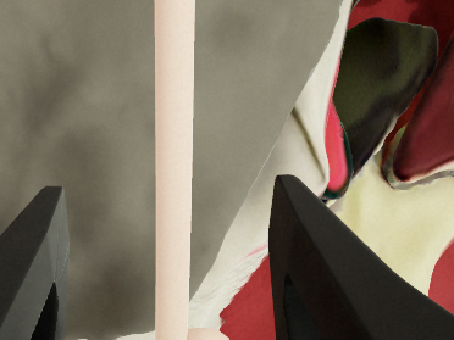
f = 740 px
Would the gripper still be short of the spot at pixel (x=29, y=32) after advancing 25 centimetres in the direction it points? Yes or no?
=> no
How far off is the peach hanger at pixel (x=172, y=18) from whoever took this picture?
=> about 15 centimetres
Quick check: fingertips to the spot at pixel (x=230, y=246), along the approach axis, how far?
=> about 16 centimetres
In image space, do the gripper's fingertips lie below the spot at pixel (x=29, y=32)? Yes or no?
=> yes
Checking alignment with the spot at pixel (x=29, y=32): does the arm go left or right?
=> left
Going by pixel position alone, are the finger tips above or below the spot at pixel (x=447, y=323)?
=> above
